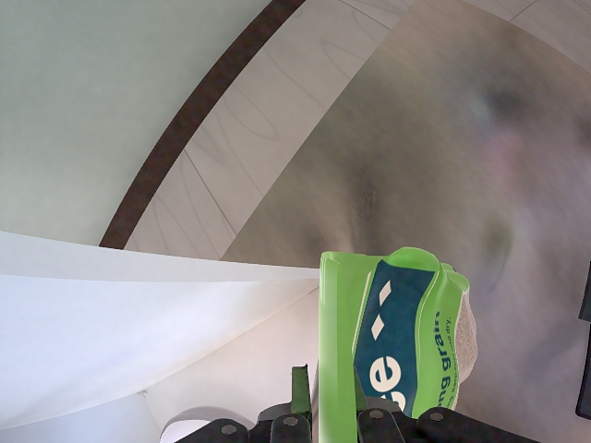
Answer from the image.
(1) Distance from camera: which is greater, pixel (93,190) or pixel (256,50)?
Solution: pixel (256,50)
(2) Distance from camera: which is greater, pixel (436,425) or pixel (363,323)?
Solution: pixel (363,323)
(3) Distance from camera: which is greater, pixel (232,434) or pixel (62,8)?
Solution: pixel (62,8)
